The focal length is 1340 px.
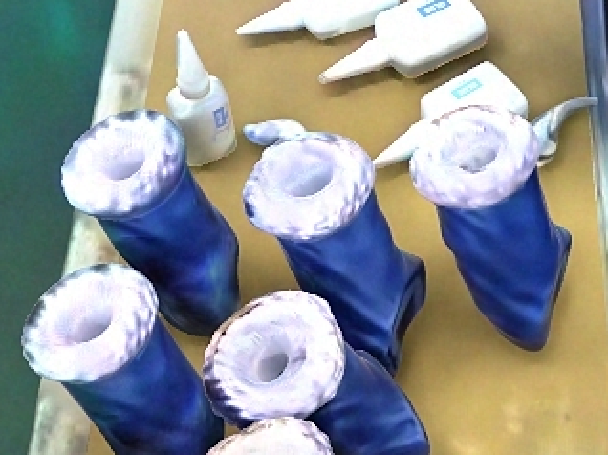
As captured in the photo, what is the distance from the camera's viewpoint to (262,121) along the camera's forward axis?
1.094 m

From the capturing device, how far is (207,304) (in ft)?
3.125

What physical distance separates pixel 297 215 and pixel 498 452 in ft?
0.735

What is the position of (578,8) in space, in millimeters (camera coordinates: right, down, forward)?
(233, -185, 1133)

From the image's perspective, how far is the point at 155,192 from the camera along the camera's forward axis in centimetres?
87.0

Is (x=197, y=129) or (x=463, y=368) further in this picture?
(x=197, y=129)

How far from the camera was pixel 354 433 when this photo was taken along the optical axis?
83.3cm

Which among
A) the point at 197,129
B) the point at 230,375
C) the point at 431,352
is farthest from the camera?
the point at 197,129

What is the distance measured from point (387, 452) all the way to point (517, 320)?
133 mm

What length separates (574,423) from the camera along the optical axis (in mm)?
929

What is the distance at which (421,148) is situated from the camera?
87.8 cm

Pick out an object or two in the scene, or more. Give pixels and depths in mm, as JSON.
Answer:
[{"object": "white glue bottle", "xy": [433, 39], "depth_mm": 1082}]

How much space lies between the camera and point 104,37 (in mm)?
1166

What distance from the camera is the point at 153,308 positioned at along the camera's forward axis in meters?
0.820

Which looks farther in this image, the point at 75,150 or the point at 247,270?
the point at 247,270

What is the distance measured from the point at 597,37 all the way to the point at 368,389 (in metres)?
0.432

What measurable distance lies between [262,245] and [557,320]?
22.6 cm

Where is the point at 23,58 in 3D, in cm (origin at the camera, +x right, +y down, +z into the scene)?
(-24.4, -14.7, 116.0)
